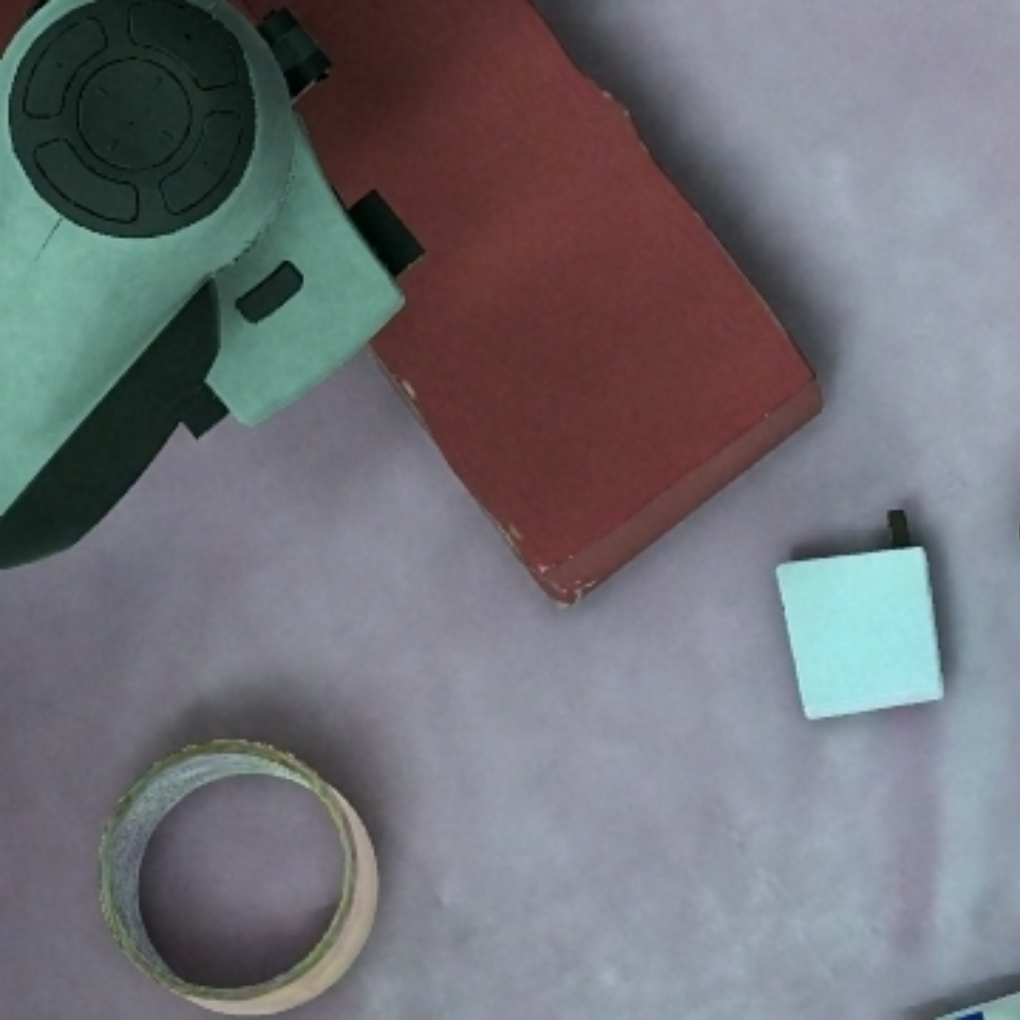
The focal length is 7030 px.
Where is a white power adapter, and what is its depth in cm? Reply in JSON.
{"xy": [834, 616], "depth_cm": 239.4}
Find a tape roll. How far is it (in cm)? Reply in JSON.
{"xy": [236, 755], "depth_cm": 236.7}
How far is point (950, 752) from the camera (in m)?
2.411
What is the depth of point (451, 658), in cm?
242.4
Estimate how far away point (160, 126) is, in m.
1.953
